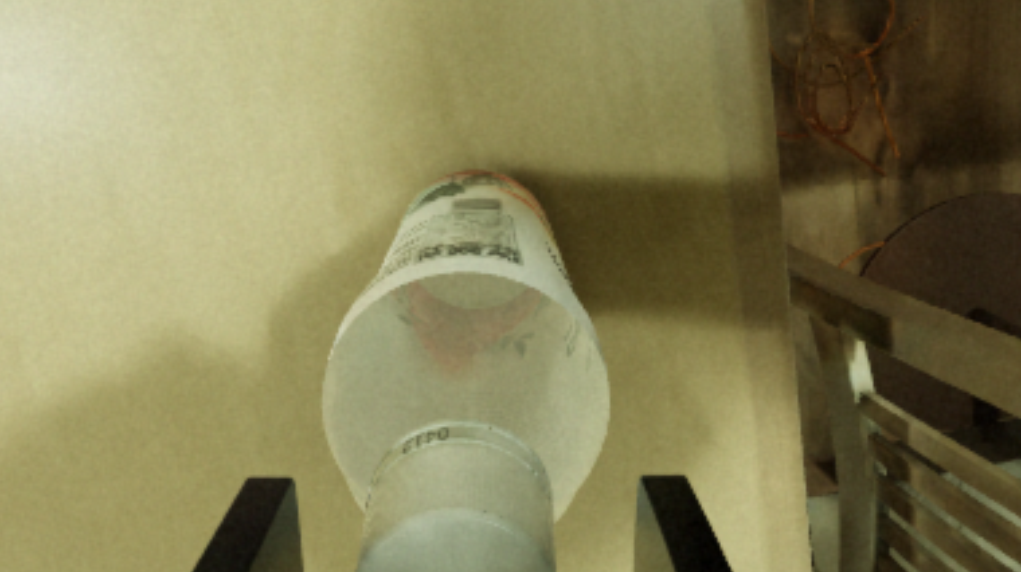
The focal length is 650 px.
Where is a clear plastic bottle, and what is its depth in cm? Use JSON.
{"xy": [460, 318], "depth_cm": 12.7}
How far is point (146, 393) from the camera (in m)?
0.314
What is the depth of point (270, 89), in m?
0.277
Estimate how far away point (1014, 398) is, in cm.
38.8
